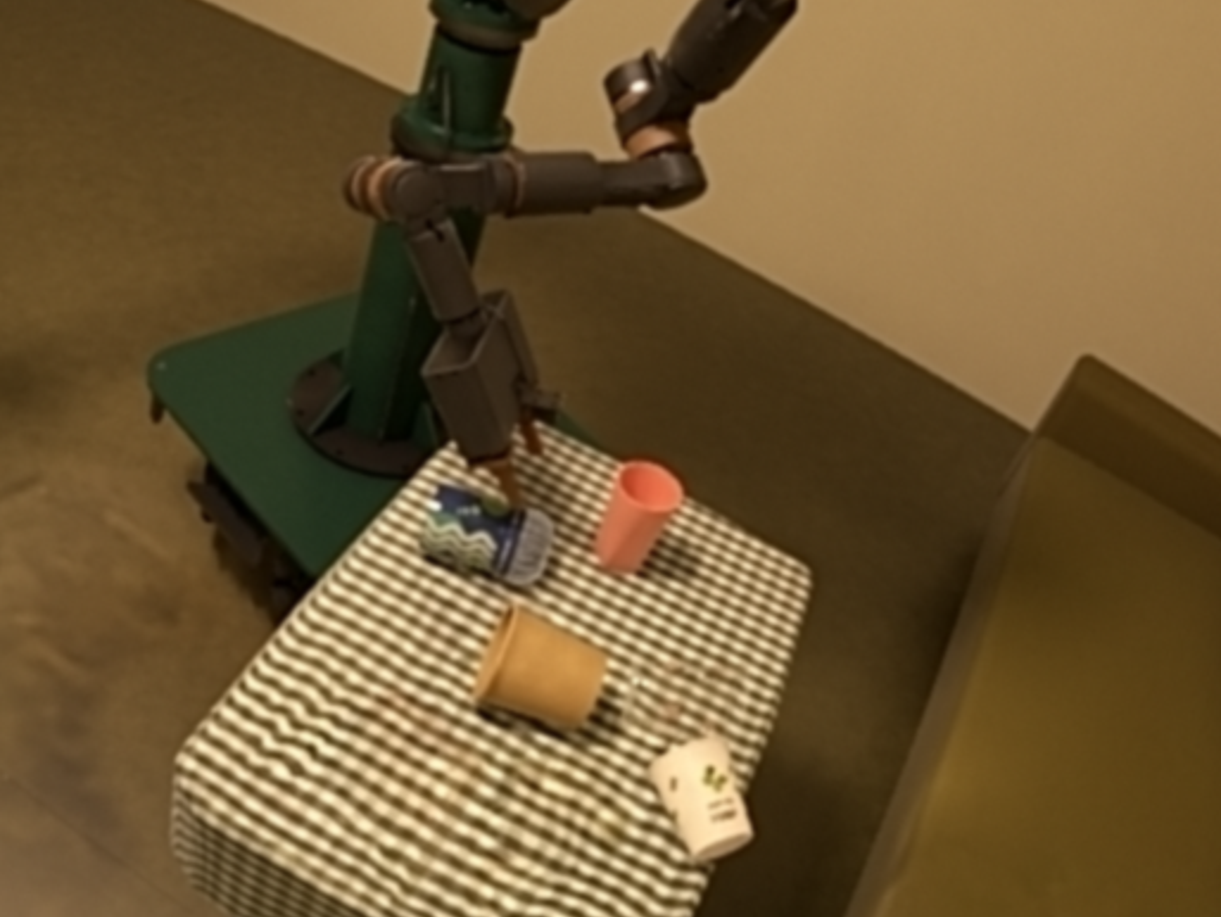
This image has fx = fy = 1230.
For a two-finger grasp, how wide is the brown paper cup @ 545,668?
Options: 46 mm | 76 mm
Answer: 76 mm
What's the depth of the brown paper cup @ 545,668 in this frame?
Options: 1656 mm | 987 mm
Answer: 987 mm
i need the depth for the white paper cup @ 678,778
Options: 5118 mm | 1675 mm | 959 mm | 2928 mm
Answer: 959 mm
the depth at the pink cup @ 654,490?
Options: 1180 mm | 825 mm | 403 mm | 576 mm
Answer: 1180 mm
